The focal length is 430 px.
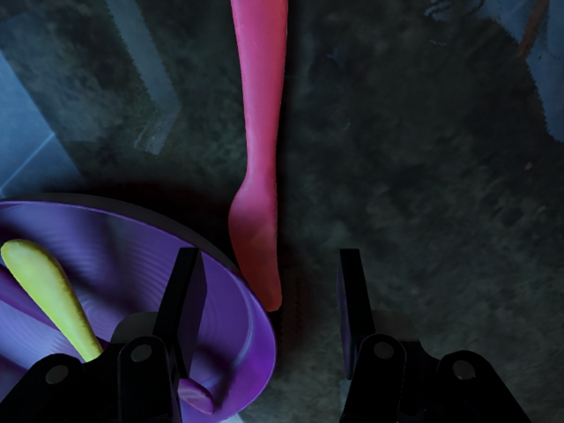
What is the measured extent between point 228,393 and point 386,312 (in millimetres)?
169

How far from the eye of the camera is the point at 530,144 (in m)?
0.171

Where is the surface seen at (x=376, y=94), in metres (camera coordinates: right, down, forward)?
(0.036, -0.044, 0.160)

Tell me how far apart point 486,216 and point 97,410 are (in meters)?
0.170

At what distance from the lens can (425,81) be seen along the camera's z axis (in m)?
0.156

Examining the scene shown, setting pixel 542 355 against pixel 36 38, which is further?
pixel 542 355

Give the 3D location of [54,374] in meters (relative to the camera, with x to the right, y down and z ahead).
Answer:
(-0.055, 0.040, 0.106)

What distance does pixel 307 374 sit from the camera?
0.891 ft

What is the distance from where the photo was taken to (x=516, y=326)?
24.1 centimetres

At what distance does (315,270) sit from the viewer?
0.216m

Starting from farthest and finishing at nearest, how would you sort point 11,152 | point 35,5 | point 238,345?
point 238,345, point 11,152, point 35,5

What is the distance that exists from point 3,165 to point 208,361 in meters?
0.151

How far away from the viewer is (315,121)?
0.547 ft

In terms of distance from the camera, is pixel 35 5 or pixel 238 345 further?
pixel 238 345

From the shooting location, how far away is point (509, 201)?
0.188 metres

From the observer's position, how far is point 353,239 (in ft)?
0.666

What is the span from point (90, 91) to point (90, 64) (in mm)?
10
